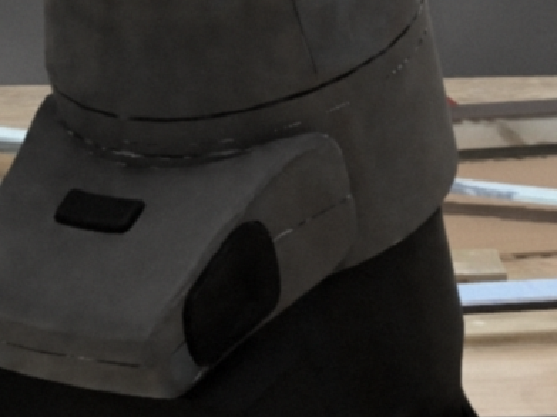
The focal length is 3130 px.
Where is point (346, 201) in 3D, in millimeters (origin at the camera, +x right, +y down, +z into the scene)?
(15, -2, 689)

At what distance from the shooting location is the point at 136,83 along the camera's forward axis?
0.68 meters

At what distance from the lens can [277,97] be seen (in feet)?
2.22

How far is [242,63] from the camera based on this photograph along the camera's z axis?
673mm

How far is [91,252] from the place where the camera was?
67.6 centimetres

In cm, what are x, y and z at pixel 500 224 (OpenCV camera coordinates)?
(13.1, 0.9, 184.5)

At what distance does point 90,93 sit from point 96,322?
0.06 metres

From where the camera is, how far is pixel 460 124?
199.7 centimetres

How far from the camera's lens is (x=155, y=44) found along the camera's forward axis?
2.212ft

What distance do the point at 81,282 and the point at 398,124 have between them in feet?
0.27

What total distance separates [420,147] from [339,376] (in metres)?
0.06

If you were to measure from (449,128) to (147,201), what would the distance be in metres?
0.08

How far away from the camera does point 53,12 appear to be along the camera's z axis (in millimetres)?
694

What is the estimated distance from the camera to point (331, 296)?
2.327 ft

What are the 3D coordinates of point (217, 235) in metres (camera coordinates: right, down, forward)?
(-0.013, 0.006, 0.667)

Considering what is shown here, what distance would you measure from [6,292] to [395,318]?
3.78 inches

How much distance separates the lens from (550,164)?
1.99 m

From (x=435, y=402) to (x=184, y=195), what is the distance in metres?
0.10
